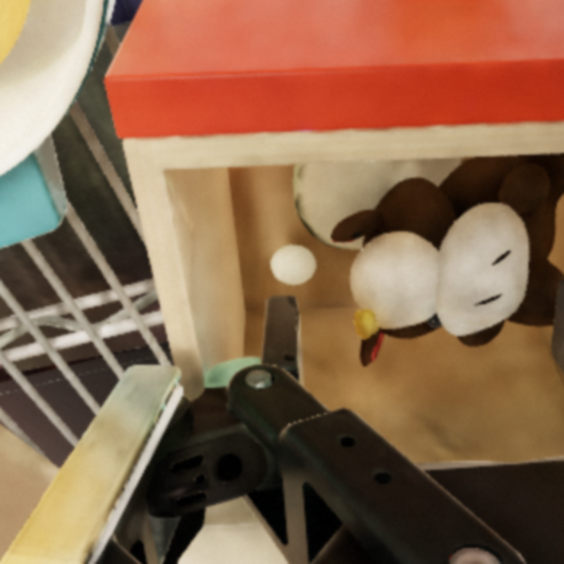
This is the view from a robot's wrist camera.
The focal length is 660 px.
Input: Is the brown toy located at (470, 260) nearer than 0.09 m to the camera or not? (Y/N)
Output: N
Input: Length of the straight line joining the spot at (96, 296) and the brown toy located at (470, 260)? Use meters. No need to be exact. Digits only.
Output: 0.18
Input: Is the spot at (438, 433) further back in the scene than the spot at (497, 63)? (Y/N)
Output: Y
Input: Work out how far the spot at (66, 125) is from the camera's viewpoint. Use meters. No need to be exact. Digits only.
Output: 0.58
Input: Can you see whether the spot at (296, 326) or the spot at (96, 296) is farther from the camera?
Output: spot at (96, 296)
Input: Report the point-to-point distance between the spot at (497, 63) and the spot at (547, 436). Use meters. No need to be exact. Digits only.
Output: 0.13
